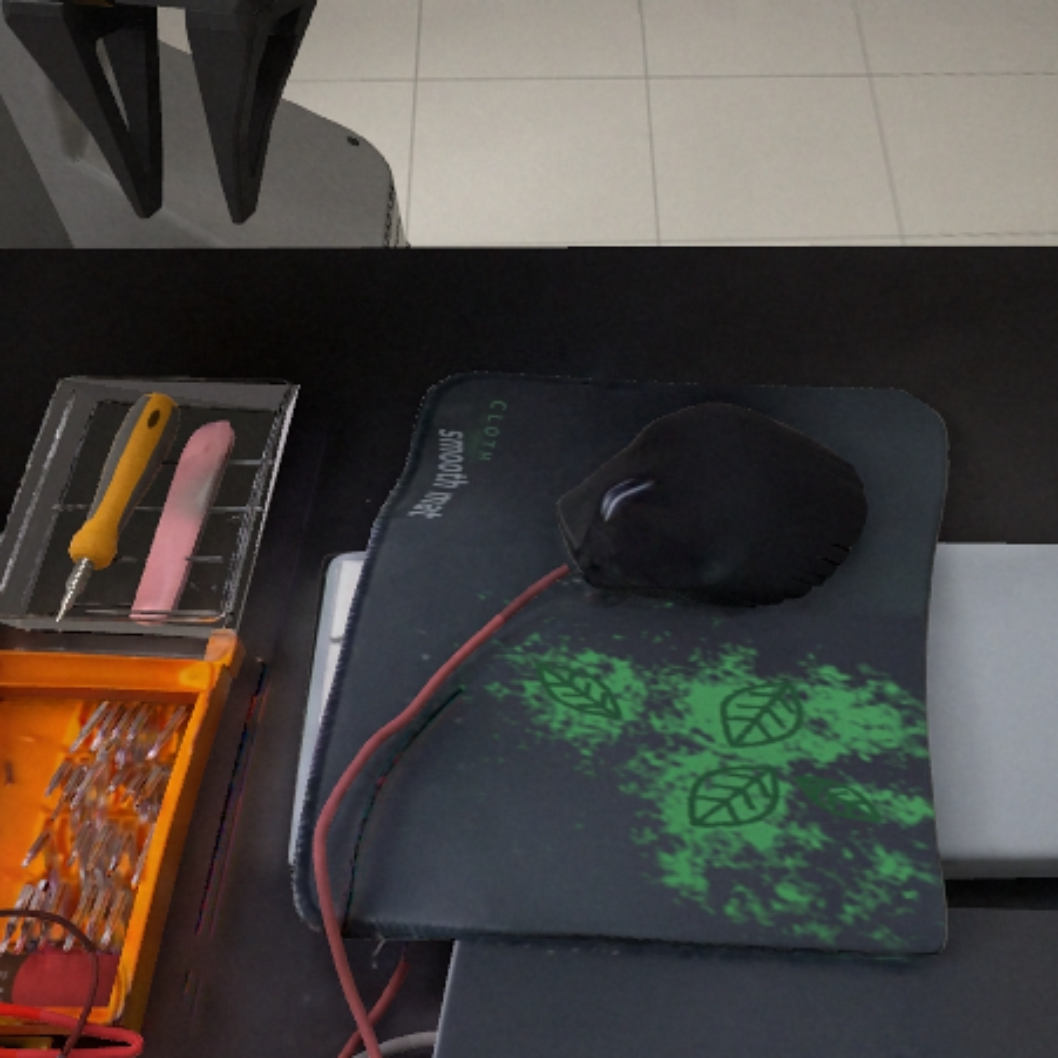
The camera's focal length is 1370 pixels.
(1) Give me the width of the black mouse located at column 735, row 543, please.
1. 8.2 inches
2. 4.2 inches
3. 16.0 inches
Solution: 2. 4.2 inches
(2) Find the depth of the black mouse located at column 735, row 543.
1. 75.8 inches
2. 18.6 inches
3. 37.5 inches
4. 9.2 inches
Solution: 2. 18.6 inches
